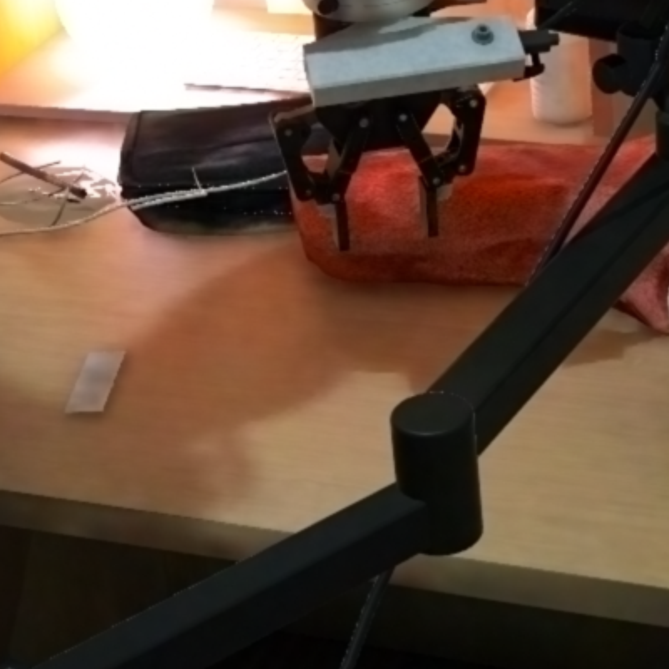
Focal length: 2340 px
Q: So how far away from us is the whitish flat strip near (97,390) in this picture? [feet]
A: 5.4
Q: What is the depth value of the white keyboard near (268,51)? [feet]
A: 6.9
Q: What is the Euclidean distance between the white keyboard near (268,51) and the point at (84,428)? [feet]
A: 2.0
